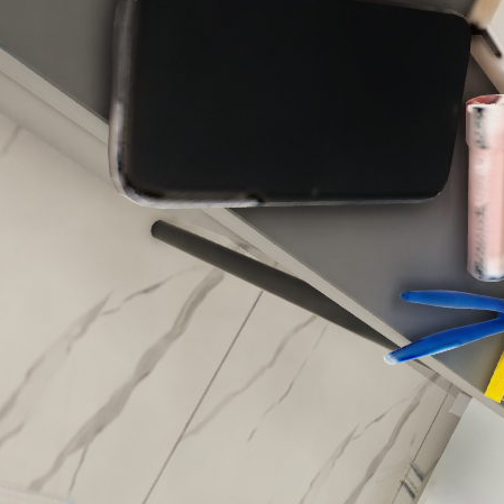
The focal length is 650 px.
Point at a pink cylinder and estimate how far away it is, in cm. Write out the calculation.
Location: (494, 230)
Opposite edges: (494, 94), (494, 281)
Span in the image = 281 - 94 = 187 px
Actual span ~ 9.0 cm
Depth = focal length * actual span / span in the image = 650 * 9.0 / 187 = 31.3 cm
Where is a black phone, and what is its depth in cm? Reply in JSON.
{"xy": [324, 74], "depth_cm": 23.8}
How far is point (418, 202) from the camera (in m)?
0.290
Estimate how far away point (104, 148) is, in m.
0.697
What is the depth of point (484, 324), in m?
0.346
